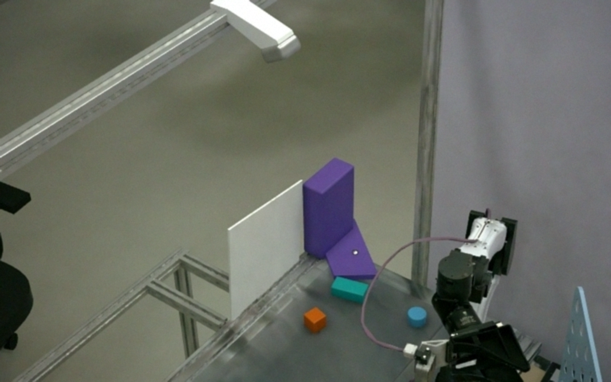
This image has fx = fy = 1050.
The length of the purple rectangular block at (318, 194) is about 0.21 m.
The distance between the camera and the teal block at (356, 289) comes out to 2.41 m.
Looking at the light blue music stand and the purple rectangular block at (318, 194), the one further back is the purple rectangular block.
